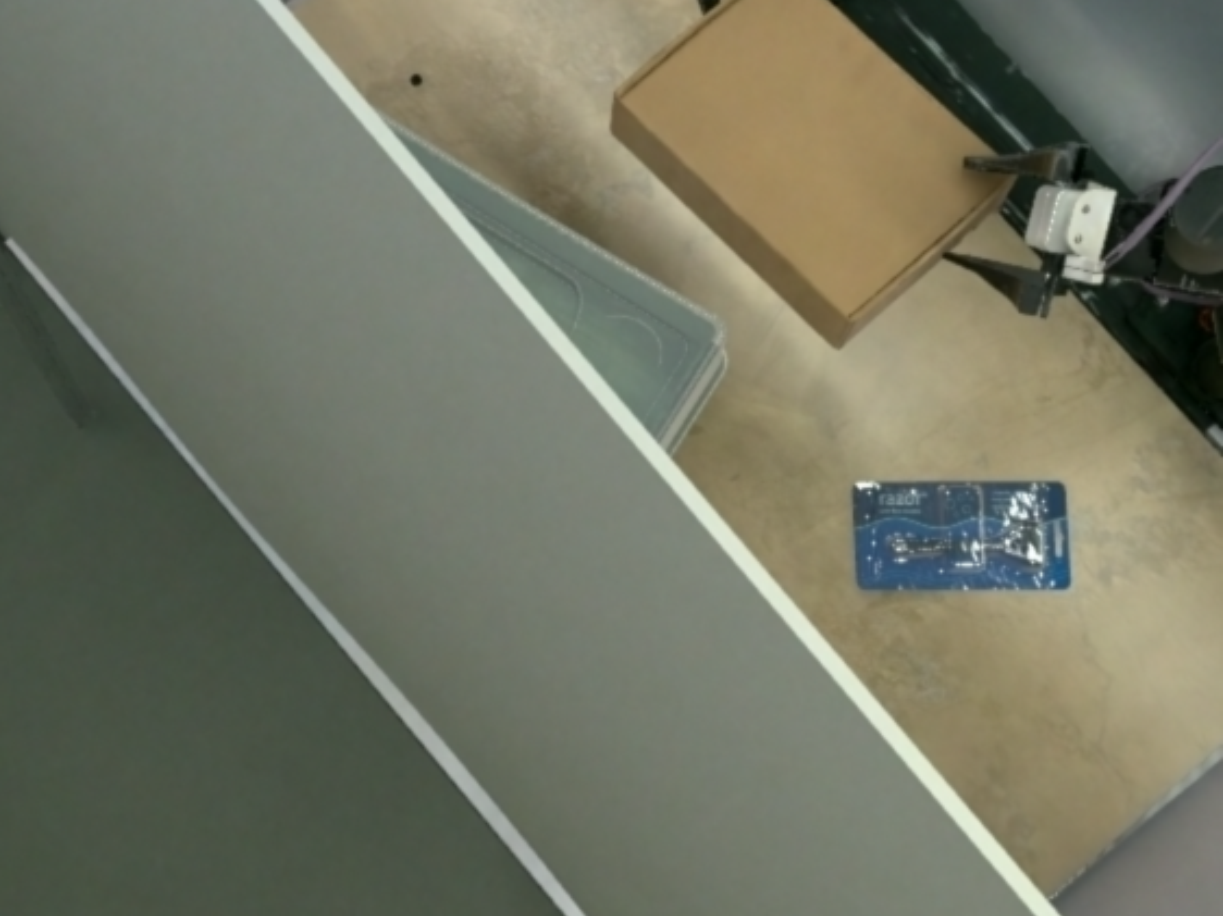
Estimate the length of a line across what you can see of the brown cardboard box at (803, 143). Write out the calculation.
Real span ≈ 27.5 cm
Edges: (686, 30), (931, 267)
Span in pixels = √((931 − 686)² + (267 − 30)²) = 341 px
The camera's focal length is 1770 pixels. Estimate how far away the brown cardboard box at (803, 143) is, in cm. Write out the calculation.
Distance = focal length × real span / span in pixels = 1770 × 27.5 / 341 = 142.7 cm
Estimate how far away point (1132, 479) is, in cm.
166.7
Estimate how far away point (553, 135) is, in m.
1.716
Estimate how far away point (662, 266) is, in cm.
169.6
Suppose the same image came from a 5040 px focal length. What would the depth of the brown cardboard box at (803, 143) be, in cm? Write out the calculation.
Distance = focal length × real span / span in pixels = 5040 × 27.5 / 341 = 406.5 cm
